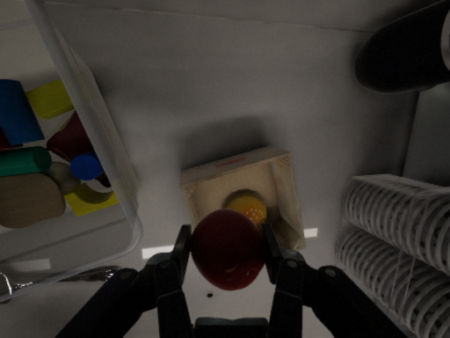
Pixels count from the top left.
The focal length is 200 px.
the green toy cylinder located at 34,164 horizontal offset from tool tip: left by 7.9 inches
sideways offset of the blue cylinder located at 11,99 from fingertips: left by 8.3 inches
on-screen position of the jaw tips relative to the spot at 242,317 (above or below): above
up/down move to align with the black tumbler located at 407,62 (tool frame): up by 5.5 inches
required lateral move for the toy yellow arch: left
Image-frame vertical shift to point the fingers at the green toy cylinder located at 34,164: up
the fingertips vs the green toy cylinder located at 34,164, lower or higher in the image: lower
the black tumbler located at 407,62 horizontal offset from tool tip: right by 7.6 inches
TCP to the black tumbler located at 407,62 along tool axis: 4.0 inches
